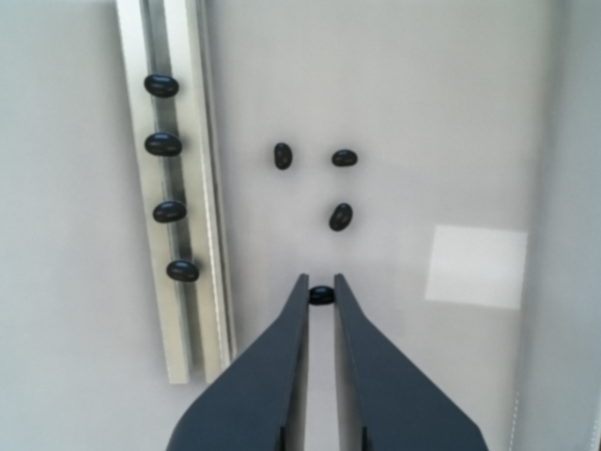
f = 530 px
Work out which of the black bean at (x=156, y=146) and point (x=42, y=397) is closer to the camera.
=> black bean at (x=156, y=146)
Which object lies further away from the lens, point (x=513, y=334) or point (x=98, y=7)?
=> point (x=513, y=334)
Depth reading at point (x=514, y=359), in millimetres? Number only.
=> 191
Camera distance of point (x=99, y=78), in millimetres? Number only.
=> 169
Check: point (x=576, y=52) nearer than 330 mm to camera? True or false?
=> true
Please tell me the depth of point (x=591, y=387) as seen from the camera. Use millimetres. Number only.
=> 162
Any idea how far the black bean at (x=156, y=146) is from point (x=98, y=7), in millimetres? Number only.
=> 51
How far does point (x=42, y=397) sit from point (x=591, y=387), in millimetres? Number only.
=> 197
